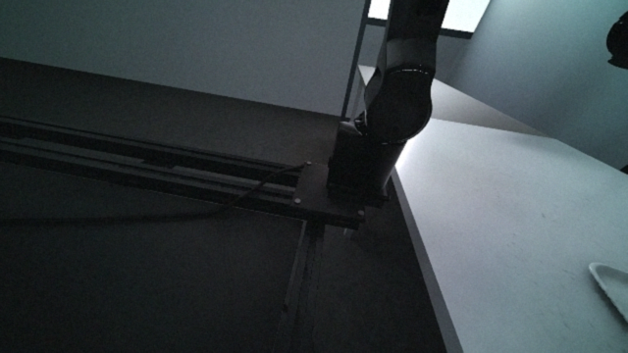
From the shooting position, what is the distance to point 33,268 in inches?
7.96

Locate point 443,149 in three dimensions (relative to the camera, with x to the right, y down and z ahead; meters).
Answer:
(0.355, -0.074, 0.519)

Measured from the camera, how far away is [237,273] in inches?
8.77

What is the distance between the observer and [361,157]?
0.244m

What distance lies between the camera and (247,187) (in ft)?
1.000

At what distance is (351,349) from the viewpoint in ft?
2.428

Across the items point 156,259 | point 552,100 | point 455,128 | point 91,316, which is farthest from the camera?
point 552,100

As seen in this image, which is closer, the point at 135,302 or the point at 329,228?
the point at 135,302

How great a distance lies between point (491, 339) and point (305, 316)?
0.600ft

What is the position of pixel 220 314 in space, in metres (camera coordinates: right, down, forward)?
(-0.094, 0.139, 0.190)

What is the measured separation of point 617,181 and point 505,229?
521 mm

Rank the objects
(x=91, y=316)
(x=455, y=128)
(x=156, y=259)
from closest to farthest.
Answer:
(x=91, y=316), (x=156, y=259), (x=455, y=128)

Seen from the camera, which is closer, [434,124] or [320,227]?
[320,227]

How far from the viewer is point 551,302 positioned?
0.220 m

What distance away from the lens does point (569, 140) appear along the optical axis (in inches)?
39.62

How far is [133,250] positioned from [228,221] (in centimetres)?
10.7

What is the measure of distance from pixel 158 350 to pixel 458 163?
0.608 meters

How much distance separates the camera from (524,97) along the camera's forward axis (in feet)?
4.212

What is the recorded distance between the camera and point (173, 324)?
180 millimetres

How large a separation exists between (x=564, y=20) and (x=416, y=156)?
166.5 centimetres

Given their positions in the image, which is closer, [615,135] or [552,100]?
[615,135]

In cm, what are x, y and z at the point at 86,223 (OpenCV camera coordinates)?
(-30.0, 6.2, 24.9)

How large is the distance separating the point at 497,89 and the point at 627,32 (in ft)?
6.202
